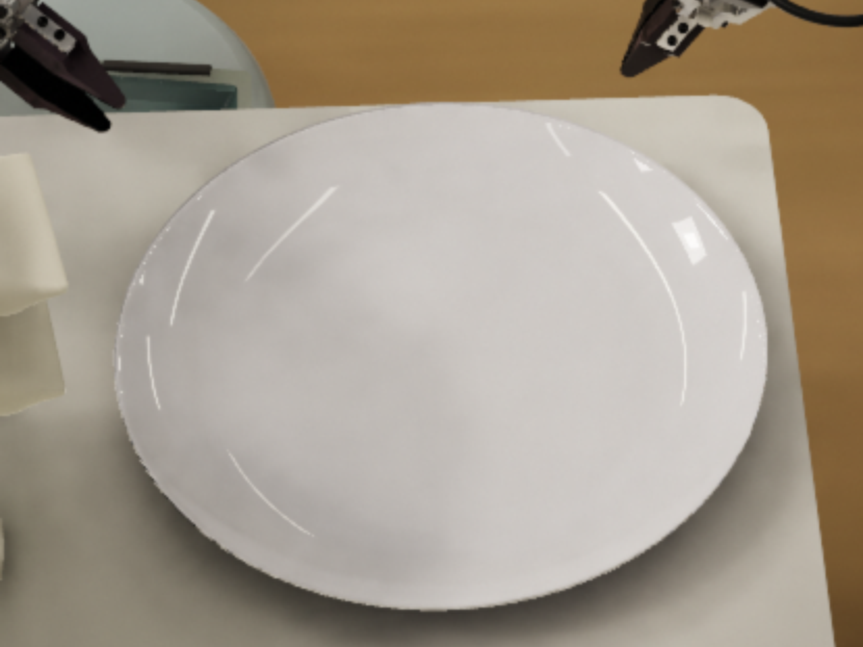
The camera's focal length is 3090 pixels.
how wide would u say the white plate is
Answer in m.
=> The white plate: about 0.31 meters.
Where along the depth axis is the white plate, counting from the camera (m)?
=> 1.52 meters or so.
